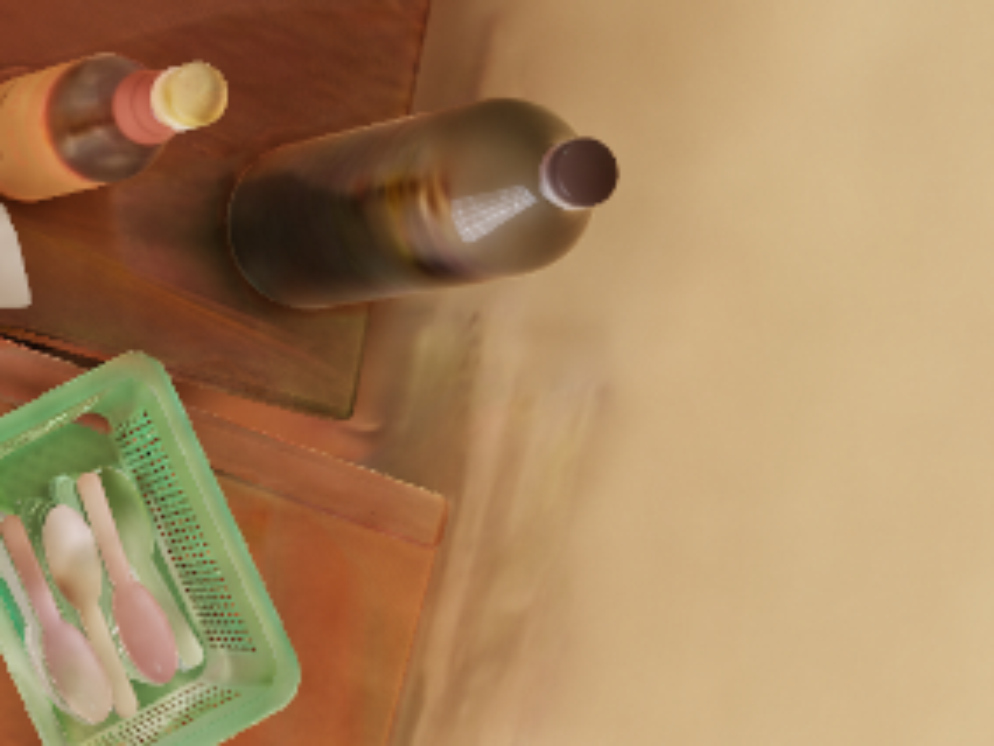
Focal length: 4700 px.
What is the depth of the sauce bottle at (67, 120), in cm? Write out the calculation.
Real size ≈ 6.8 cm
Edge pixels: (54, 66), (84, 188)
Size in pixels = √((84 − 54)² + (188 − 66)²) = 126 px
Distance from the camera = focal length × real size / size in pixels = 4700 × 6.8 / 126 = 253.7 cm
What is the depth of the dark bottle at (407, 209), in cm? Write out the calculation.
Real size ≈ 9.1 cm
Edge pixels: (391, 122), (423, 290)
Size in pixels = √((423 − 391)² + (290 − 122)²) = 171 px
Distance from the camera = focal length × real size / size in pixels = 4700 × 9.1 / 171 = 250.1 cm
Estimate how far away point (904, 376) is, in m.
2.18
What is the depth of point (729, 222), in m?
2.39
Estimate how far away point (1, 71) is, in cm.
261.0
